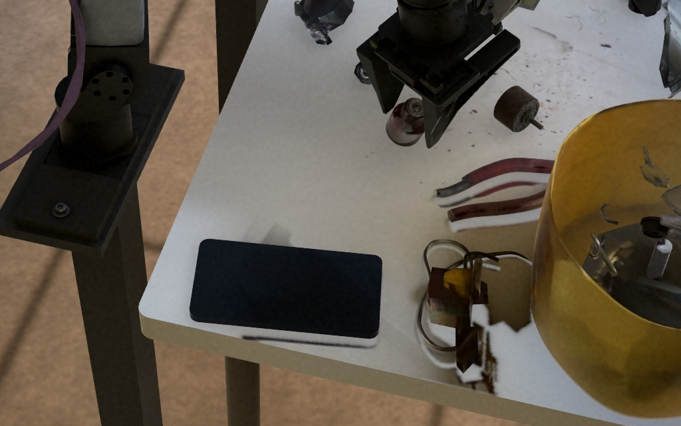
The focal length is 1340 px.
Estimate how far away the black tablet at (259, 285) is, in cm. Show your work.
Physical span ≈ 15.5 cm
Edge pixels: (194, 279), (380, 297)
Span in the image = √((380 - 194)² + (297 - 279)²) = 187 px
Distance = focal length · physical span / span in the image = 1340 · 15.5 / 187 = 111.1 cm
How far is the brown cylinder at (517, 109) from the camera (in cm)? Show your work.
Physical span ≈ 4.8 cm
Edge pixels: (500, 96), (542, 128)
Span in the image = √((542 - 500)² + (128 - 96)²) = 53 px
Distance = focal length · physical span / span in the image = 1340 · 4.8 / 53 = 121.4 cm
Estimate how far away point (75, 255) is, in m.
1.29
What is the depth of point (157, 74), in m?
1.24
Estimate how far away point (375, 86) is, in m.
1.20
